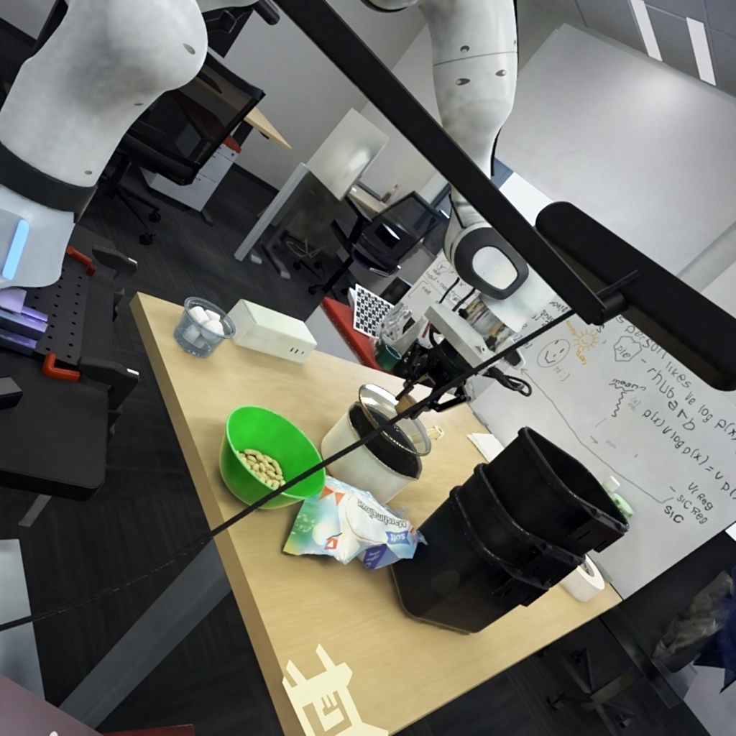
[request] what is distance of the white box at 274,336 to the camera
[reply] About 1.023 m
[request] what is distance of the clear cup at 190,335 to the camera
[reply] About 0.843 m
[request] what is distance of point 172,695 to the camera
[reply] About 1.237 m
[request] what is distance of point 385,94 to the camera
[reply] About 0.260 m
[request] what is distance of point 67,516 to the camera
[reply] About 1.390 m
[request] what is distance of point 49,479 to the camera
[reply] About 0.548 m
[request] How far is point 486,690 from me, looking through this camera?
[reply] About 2.022 m
[request] Camera-to-point 463,466 range?
[reply] About 1.323 m
